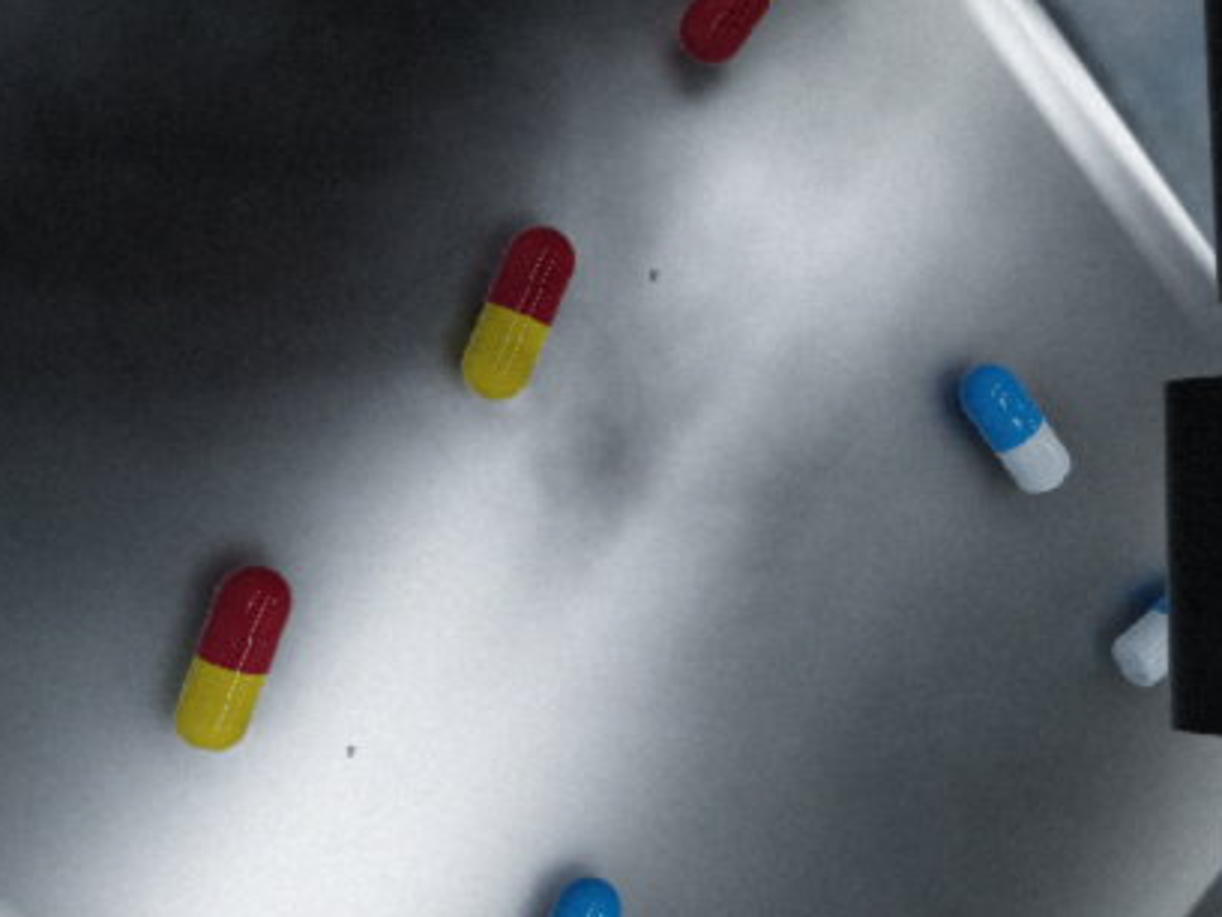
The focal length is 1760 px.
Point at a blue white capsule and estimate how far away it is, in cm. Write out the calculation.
Pixel: (998, 415)
Opposite edges: (972, 368), (1055, 485)
Size in pixels = √((1055 - 972)² + (485 - 368)²) = 143 px
Physical size ≈ 1.8 cm
Distance from the camera = focal length · physical size / size in pixels = 1760 · 1.8 / 143 = 22.2 cm
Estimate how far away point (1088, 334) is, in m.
0.23
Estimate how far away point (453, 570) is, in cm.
19.2
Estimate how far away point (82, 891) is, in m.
0.18
